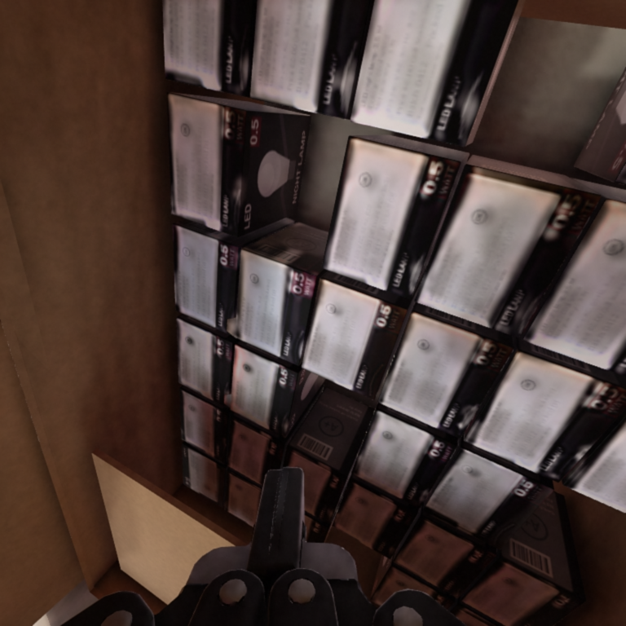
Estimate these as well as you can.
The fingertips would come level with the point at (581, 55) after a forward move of 4.3 centimeters.
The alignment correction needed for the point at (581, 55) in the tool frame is 10.7 centimeters to the right and 14.7 centimeters up.
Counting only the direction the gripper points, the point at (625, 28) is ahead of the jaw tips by 8.1 centimeters.
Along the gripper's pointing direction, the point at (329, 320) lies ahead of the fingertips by 5.1 centimeters.
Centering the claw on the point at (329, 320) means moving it 1.6 centimeters to the right and 4.6 centimeters up.
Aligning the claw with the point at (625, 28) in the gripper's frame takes 15.2 centimeters to the right and 17.8 centimeters up.
